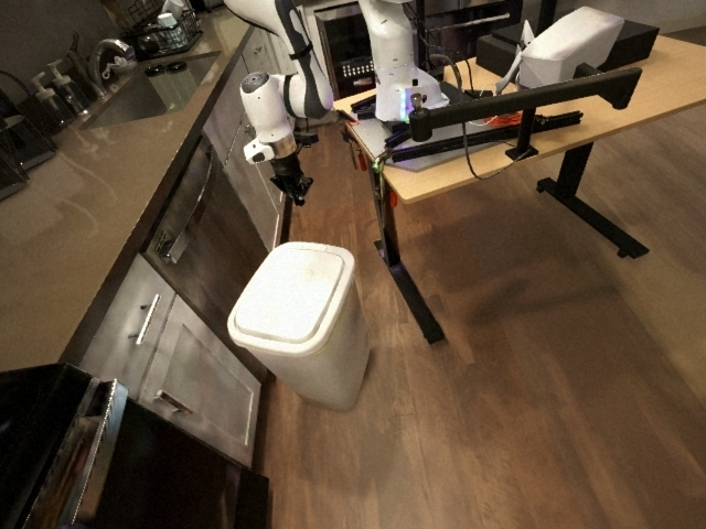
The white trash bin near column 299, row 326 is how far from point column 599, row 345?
around 1.20 meters

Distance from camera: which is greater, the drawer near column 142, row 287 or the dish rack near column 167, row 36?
the dish rack

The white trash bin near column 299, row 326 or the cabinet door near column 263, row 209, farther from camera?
the cabinet door

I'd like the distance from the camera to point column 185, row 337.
around 0.97 meters

